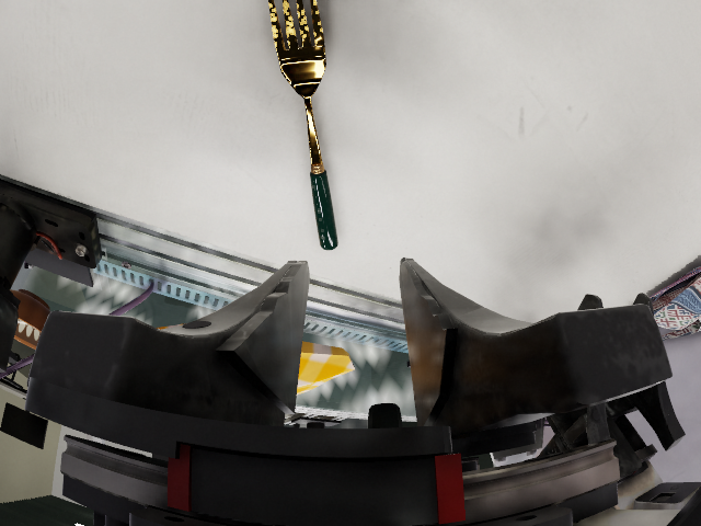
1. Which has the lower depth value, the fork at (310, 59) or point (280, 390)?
Point (280, 390) is closer to the camera.
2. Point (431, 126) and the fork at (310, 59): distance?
The distance is about 79 mm.
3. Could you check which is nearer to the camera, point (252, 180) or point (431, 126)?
The nearer one is point (431, 126).
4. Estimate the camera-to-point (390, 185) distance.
Its depth is about 218 mm.
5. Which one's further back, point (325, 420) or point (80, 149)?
That would be point (325, 420).
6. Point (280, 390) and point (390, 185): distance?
roughly 157 mm
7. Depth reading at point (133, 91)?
Its depth is about 149 mm.
